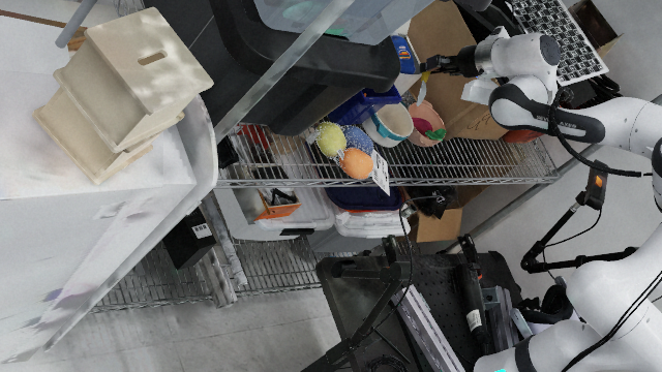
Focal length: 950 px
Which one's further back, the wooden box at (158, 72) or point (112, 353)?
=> point (112, 353)
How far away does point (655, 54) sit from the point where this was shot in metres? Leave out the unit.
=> 2.65
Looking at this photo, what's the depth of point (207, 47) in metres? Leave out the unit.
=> 1.84
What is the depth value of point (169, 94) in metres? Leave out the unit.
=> 1.49
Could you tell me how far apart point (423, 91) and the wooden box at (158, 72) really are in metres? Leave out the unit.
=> 0.92
